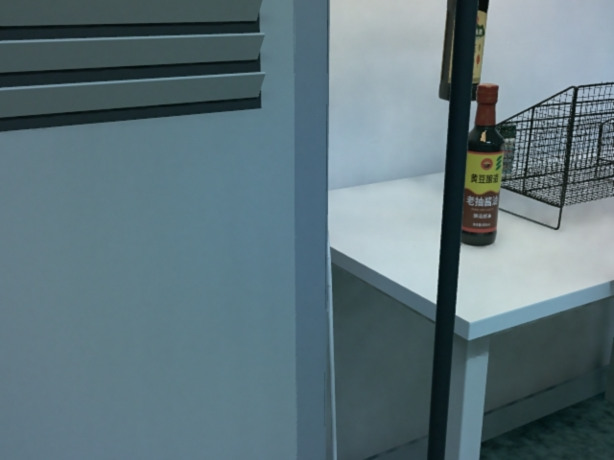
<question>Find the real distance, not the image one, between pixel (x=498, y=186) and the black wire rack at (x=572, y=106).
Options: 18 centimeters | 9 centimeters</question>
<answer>18 centimeters</answer>
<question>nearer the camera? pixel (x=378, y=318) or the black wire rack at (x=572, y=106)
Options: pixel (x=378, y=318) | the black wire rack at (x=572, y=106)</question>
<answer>the black wire rack at (x=572, y=106)</answer>
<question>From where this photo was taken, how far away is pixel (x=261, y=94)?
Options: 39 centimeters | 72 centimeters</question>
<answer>72 centimeters</answer>
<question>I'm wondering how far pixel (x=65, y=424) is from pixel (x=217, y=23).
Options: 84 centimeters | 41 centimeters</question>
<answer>41 centimeters</answer>
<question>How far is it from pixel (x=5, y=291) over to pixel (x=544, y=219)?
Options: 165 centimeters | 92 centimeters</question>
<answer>92 centimeters</answer>
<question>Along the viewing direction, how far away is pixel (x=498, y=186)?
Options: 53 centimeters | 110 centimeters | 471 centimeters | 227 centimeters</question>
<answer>110 centimeters</answer>
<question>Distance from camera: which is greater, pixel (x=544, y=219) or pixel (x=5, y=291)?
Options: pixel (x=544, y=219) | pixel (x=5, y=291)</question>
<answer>pixel (x=544, y=219)</answer>
